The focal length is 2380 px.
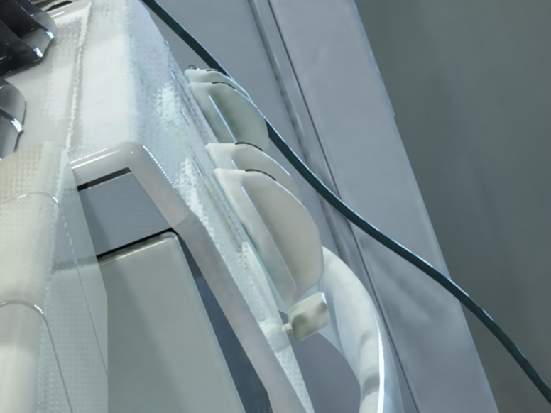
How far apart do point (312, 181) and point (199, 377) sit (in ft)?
3.39

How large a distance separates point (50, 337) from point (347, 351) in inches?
27.64

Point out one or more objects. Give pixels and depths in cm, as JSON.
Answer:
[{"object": "stove knob", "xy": [246, 123], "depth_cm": 123.1}]

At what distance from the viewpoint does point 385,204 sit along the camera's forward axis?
90.20 inches

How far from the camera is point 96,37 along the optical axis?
3.745 ft

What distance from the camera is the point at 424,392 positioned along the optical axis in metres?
2.32

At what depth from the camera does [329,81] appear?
2270 millimetres

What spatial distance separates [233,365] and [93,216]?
35.3cm

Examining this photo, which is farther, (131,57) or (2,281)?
(131,57)

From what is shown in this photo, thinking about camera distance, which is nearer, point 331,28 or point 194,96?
point 194,96

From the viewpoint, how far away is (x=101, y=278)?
719 mm

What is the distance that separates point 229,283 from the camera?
74.5cm

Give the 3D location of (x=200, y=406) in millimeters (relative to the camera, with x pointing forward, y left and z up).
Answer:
(735, 23, -62)

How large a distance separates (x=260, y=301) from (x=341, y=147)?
4.719 ft

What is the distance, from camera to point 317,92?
2271 millimetres

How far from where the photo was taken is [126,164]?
0.72 meters

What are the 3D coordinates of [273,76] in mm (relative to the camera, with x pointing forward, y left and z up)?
(2259, 2, 123)

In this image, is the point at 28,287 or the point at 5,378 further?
the point at 28,287
